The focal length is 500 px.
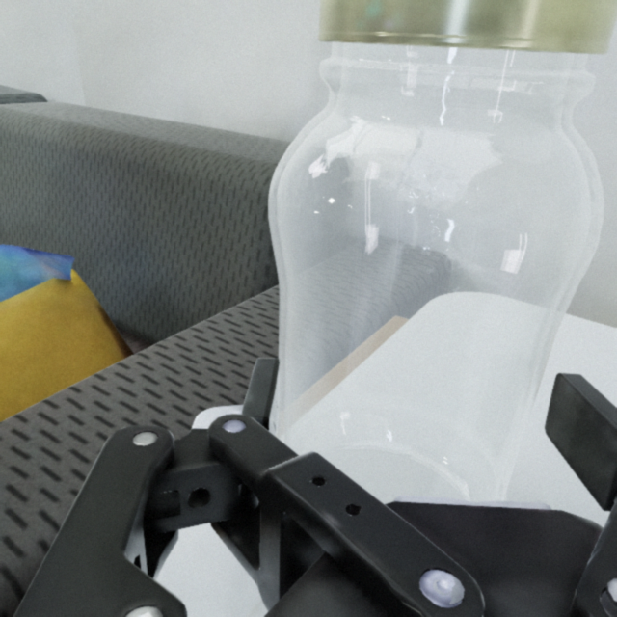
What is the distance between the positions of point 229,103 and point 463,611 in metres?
0.75

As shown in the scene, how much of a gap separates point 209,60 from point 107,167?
0.22 m

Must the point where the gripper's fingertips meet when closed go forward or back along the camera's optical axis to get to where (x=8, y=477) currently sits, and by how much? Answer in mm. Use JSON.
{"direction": "forward", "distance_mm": 107}

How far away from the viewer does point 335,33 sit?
0.347 feet

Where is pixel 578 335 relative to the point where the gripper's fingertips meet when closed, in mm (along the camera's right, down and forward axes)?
(145, -4, 160)

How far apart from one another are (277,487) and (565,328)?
30.8cm

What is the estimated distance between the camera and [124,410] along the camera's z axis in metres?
0.33

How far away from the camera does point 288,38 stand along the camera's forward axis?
24.96 inches

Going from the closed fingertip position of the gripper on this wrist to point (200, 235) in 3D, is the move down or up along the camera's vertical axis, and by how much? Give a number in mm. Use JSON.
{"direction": "up", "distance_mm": 107}

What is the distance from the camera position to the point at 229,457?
0.339ft

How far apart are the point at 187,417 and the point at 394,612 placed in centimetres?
27.0

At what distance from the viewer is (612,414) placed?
0.427 feet

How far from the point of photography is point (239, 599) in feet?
0.54

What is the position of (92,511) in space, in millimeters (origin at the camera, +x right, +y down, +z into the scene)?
(-37, 35, 86)

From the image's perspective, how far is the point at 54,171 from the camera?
0.72m

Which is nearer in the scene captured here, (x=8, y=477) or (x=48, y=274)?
(x=8, y=477)

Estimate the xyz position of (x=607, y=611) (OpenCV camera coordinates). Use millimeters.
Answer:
(40, 41, 68)

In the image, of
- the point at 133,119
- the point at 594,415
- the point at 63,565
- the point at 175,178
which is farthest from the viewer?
the point at 133,119

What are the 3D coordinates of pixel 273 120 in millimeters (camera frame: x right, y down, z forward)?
(-49, -260, 693)

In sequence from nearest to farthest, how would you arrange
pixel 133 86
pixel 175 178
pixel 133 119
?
pixel 175 178 < pixel 133 119 < pixel 133 86

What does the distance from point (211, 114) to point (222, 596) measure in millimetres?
713

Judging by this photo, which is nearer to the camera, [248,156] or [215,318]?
[215,318]

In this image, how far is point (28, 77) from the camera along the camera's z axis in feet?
3.29

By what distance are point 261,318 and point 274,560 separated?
347mm

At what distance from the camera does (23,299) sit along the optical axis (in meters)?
0.50

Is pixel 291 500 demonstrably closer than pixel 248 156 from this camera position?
Yes

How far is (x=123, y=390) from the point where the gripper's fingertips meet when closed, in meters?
0.24
